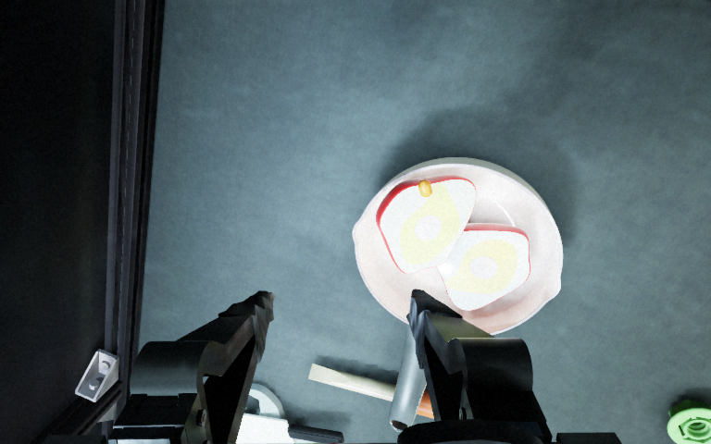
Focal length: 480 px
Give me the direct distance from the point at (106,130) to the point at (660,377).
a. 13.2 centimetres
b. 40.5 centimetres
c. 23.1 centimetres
b. 40.5 centimetres

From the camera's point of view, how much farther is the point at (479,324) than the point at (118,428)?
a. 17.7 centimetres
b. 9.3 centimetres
a. 17.7 centimetres

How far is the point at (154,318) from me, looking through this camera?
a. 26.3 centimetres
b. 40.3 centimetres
b. 40.3 centimetres

